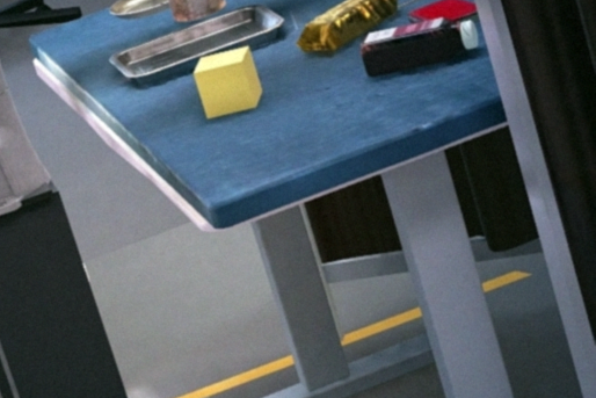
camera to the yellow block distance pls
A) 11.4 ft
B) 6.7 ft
A
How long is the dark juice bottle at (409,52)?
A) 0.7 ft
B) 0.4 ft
B
